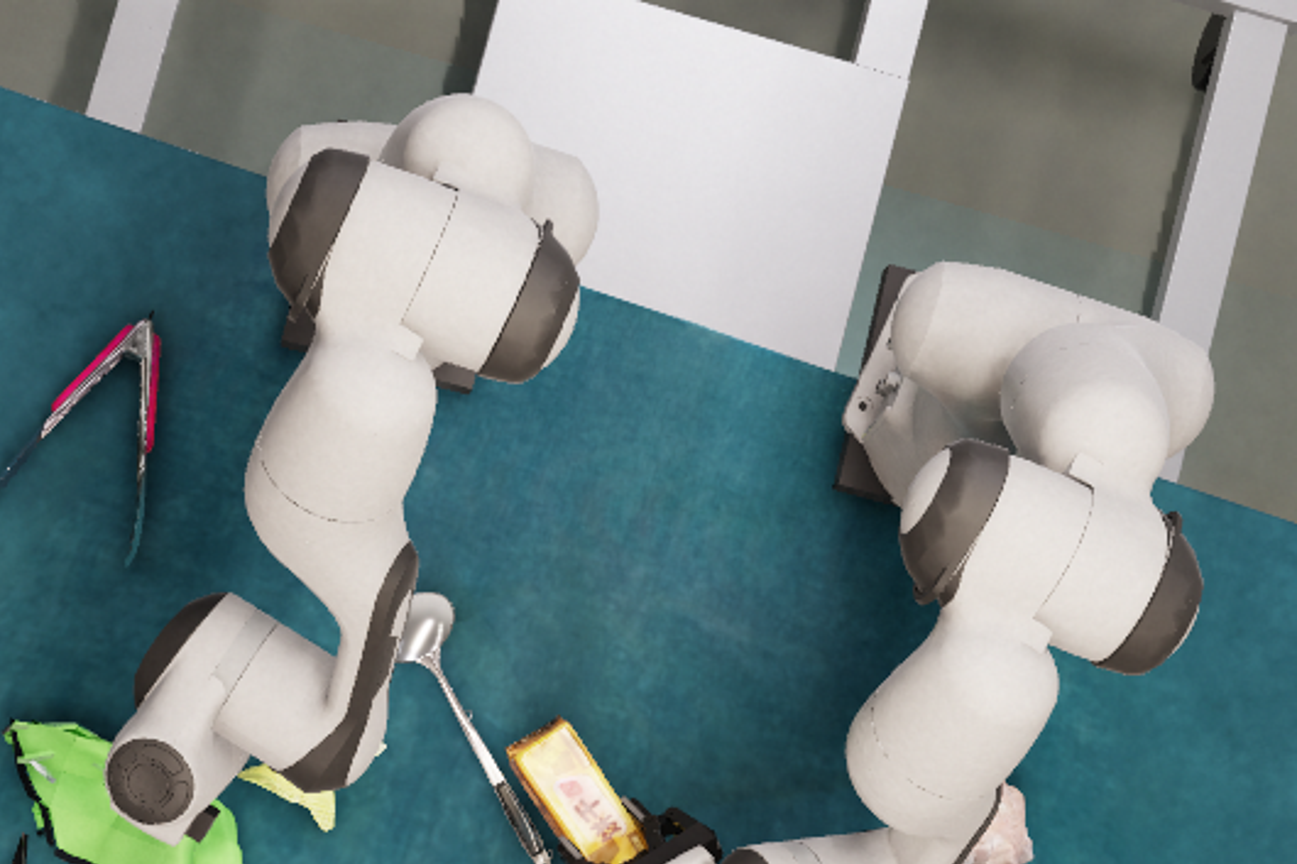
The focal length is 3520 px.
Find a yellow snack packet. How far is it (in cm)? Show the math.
Pixel: (546, 752)
Edge pixels: (546, 818), (606, 778)
Apparent span = √((606 − 546)² + (818 − 778)²) = 72 px
True span ≈ 6.1 cm
Depth = focal length × true span / apparent span = 3520 × 6.1 / 72 = 298.2 cm
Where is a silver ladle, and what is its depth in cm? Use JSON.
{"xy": [422, 627], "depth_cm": 304.0}
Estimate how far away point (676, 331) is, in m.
3.095
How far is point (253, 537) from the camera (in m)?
3.043
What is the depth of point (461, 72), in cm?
385.3
